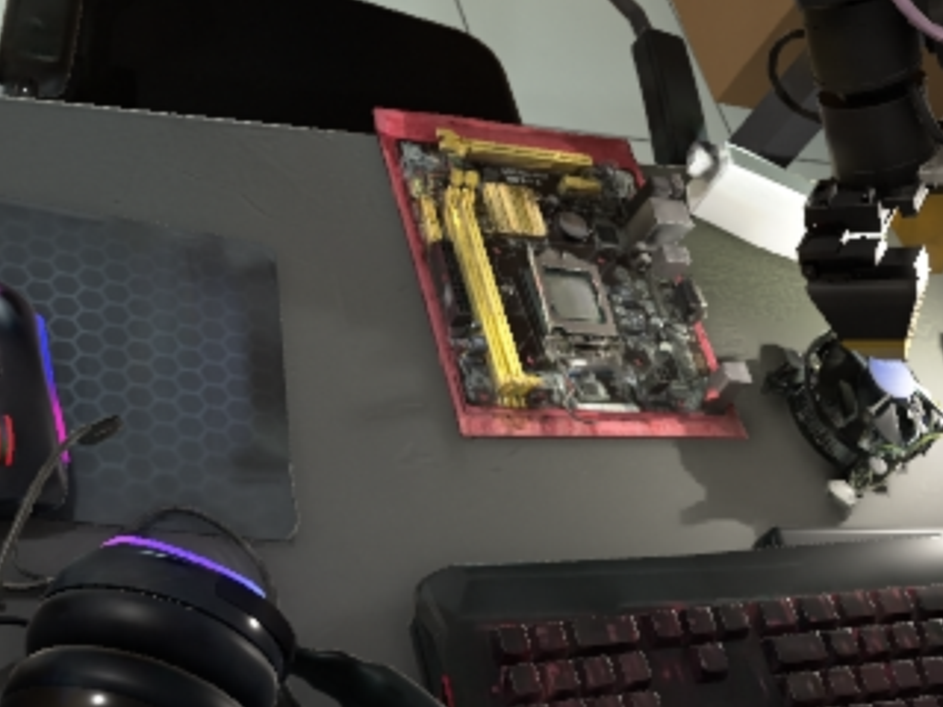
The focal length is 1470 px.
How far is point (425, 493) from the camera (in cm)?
74.6
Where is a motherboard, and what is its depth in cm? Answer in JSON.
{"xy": [502, 325], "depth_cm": 82.5}
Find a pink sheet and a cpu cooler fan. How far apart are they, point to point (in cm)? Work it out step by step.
Pink sheet: at (511, 428), depth: about 79.2 cm
Cpu cooler fan: at (861, 431), depth: about 85.5 cm
Difference in the image plane: about 20.6 cm
Depth difference = 85.5 - 79.2 = 6.3 cm
Straight-line distance = sqrt(difference in the image plane^2 + depth difference^2) = sqrt(20.6^2 + 6.3^2) = 21.5 cm
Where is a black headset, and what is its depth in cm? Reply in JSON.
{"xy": [145, 670], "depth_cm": 53.3}
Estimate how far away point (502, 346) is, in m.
0.81
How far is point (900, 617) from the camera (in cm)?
75.8
